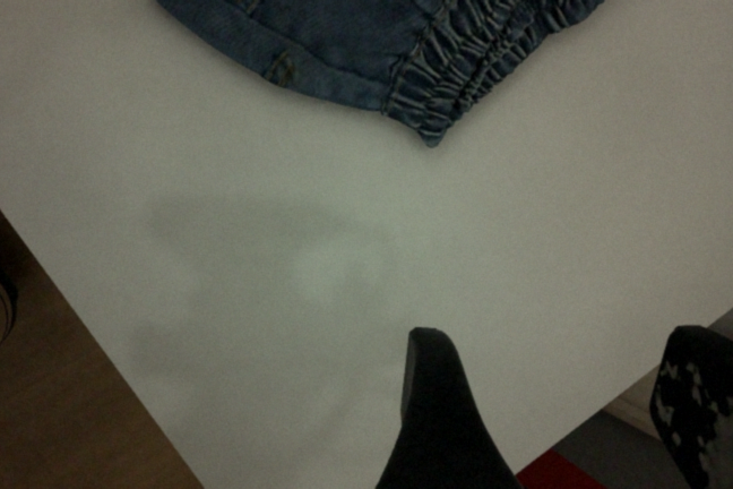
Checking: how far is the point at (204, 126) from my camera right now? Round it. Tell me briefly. Approximately 0.33 metres.
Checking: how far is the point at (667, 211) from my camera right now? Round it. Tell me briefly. Approximately 0.43 metres.
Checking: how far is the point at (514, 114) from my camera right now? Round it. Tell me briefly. Approximately 0.38 metres.
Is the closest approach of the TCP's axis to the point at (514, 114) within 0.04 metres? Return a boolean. False
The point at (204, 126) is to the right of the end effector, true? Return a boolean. False
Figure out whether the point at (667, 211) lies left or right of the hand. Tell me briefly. Right for the point at (667, 211).
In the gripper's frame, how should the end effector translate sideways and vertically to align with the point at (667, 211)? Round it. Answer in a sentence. It's 0.19 metres to the right and 0.08 metres down in the gripper's frame.
